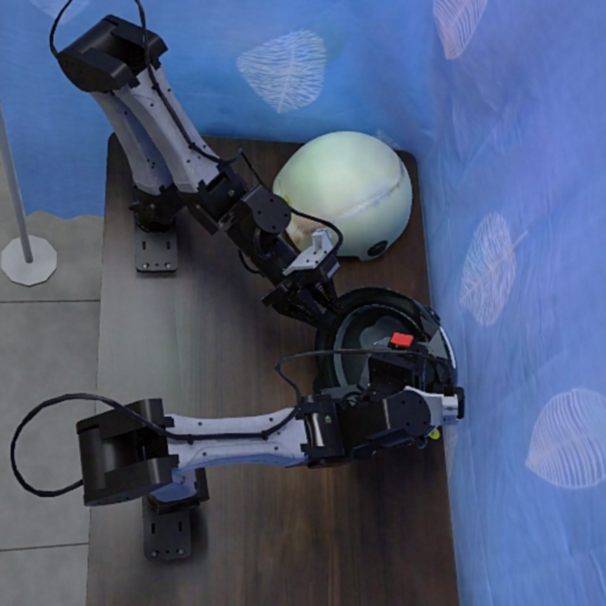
| measured distance the surface at (393,476) to the surface at (343,198) | 0.5 m. |
| the surface at (246,567) depth (from camera) | 1.3 m. |
| range to the surface at (5,533) | 1.9 m. |
| measured depth of the surface at (430,549) | 1.4 m. |
